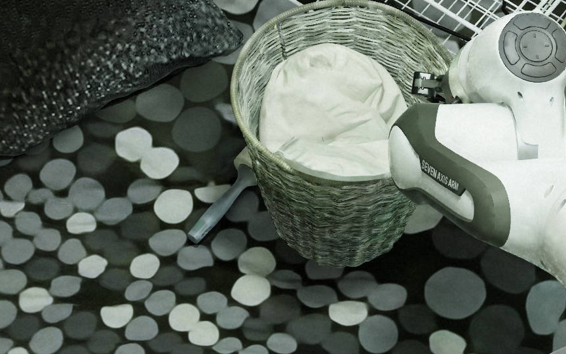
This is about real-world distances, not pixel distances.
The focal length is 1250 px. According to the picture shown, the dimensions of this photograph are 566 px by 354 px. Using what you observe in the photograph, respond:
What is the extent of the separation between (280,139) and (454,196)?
50.9 cm

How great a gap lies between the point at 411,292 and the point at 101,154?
50.5 centimetres

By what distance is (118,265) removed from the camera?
179.9cm

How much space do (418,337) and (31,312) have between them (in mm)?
540

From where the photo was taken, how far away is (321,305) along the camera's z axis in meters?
1.72

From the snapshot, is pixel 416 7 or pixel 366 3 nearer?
pixel 366 3

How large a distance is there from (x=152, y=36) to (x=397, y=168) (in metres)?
0.76

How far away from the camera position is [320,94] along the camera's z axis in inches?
61.54

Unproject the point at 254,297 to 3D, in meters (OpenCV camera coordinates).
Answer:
(-0.040, 0.167, 1.732)

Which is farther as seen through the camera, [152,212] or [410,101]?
[152,212]

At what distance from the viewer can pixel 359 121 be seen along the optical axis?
1.59m

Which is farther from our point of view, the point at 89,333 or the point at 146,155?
the point at 146,155

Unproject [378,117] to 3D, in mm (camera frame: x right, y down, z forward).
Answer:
(122, -76, 1606)

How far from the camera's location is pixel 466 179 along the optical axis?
3.491ft

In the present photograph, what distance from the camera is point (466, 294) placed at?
1.74 meters

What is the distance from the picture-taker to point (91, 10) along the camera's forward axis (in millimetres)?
1854

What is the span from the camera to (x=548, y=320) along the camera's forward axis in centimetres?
178.0

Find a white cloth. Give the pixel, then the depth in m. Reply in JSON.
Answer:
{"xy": [304, 96], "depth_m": 1.555}
